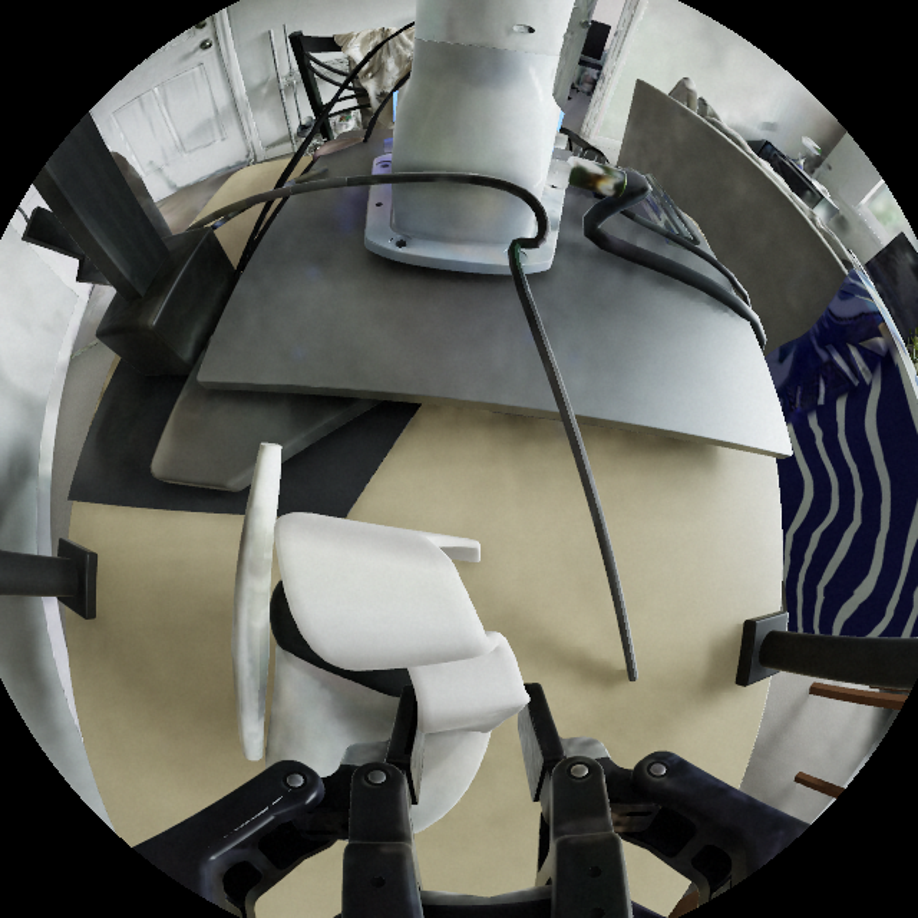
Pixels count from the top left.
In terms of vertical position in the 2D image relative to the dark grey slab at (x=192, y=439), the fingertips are further down.
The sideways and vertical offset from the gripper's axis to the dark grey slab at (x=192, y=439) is 7 in to the left and 4 in up.
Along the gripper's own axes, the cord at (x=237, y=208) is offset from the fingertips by 6 in to the left, 10 in up and 3 in forward.
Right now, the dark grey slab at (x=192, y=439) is 9 in from the gripper tips.
